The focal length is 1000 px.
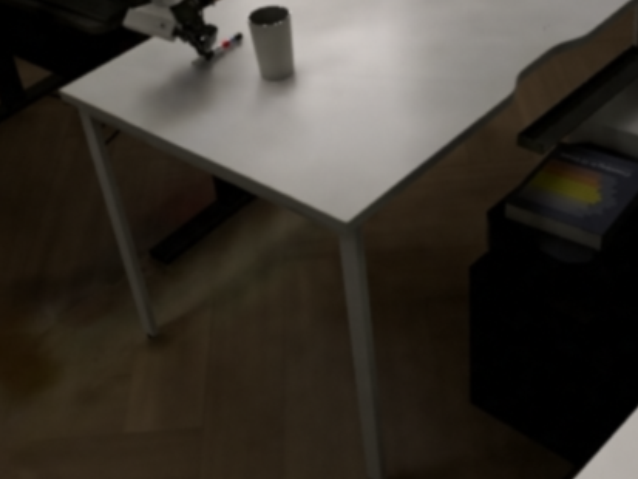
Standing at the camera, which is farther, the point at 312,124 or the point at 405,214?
the point at 405,214

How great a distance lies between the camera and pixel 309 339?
2.466 metres

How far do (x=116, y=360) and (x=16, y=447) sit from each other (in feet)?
1.058

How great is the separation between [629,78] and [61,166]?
6.802 ft

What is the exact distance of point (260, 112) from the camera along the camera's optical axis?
1.917 m

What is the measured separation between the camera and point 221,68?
2067mm

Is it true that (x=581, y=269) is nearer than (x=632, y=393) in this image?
Yes

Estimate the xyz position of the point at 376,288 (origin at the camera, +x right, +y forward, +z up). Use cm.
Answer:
(14.6, 258.5, -12.5)

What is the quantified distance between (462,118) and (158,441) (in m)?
1.017

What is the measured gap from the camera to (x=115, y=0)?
2.257m

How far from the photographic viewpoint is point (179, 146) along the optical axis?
185.5 cm

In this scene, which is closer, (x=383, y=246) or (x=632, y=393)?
(x=632, y=393)

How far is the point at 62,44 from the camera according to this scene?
2785mm

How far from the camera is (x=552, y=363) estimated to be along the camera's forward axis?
1.980m

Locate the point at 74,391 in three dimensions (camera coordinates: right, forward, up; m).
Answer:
(-0.590, 2.404, -0.368)

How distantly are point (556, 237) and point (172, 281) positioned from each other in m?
1.143

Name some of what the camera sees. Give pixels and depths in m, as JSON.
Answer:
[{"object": "white mug", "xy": [271, 39], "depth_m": 1.935}, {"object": "dark blue book", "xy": [583, 203], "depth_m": 1.925}]

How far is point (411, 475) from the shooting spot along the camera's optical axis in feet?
6.974
